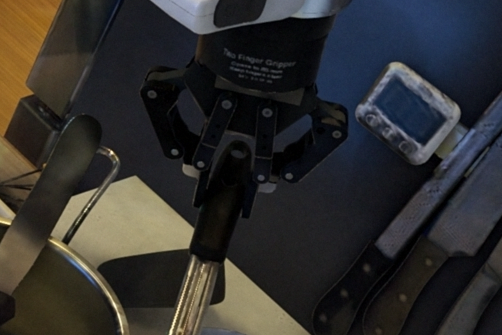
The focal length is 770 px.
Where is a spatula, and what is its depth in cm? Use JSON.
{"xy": [25, 227], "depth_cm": 53.6}
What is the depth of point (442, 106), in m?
0.659
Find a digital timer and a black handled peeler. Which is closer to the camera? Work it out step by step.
Digital timer: at (409, 110), depth ≈ 67.3 cm
Black handled peeler: at (207, 239), depth ≈ 51.7 cm
Comparison: 51.7 < 67.3
Answer: black handled peeler
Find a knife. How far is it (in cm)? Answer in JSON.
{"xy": [334, 313], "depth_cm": 76.5}
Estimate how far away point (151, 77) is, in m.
0.485
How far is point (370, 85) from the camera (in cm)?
71.2
